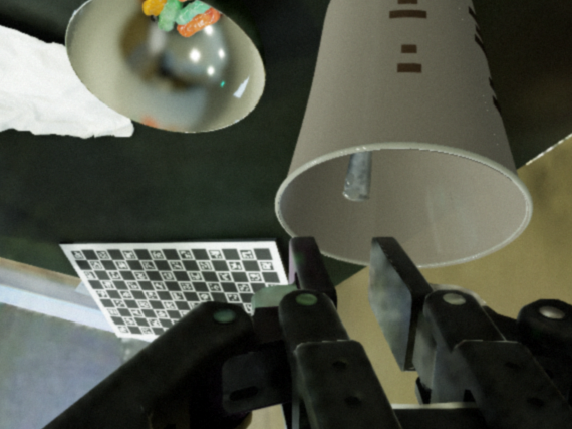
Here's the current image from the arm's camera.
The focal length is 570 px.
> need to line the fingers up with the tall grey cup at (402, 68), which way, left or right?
Right.
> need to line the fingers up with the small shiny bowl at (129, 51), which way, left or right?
Left.
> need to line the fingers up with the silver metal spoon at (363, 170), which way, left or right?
Right.
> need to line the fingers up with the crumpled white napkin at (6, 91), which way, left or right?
Left.
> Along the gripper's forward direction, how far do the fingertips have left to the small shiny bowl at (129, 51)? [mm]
Around 246mm forward.
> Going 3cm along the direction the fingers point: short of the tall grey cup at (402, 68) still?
yes
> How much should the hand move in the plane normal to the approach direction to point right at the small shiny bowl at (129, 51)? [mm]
Move the gripper 103mm left and 44mm up.
